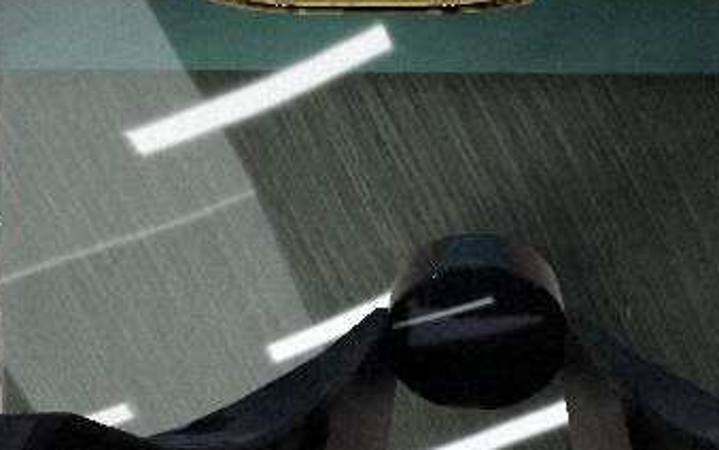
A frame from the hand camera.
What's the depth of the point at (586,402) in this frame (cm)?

10.4 cm

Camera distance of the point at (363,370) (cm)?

10.7 cm

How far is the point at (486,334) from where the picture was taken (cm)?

12.8 cm

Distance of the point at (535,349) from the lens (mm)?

128 mm

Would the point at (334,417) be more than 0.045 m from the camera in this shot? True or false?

true

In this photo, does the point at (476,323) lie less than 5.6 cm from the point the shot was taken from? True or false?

false

